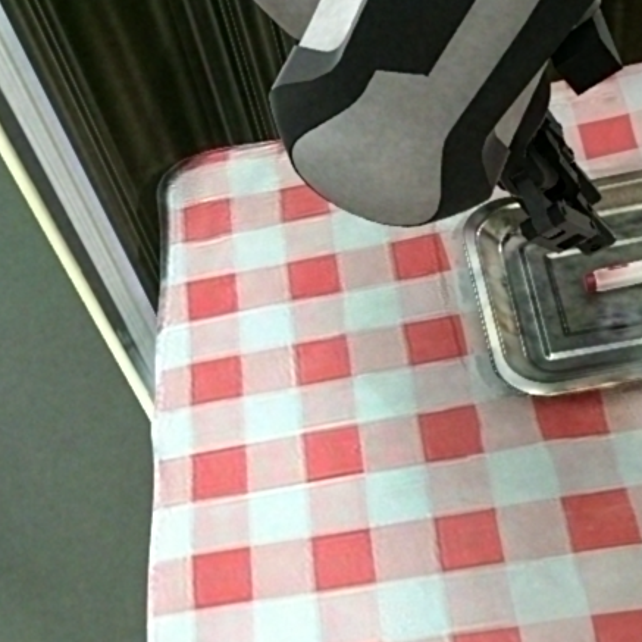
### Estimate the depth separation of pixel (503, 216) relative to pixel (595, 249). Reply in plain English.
Estimated 14.0 cm.

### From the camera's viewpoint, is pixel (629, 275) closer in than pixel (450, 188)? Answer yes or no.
No.

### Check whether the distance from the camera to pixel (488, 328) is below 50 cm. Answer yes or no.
No.

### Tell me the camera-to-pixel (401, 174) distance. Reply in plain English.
Roughly 42.9 cm.

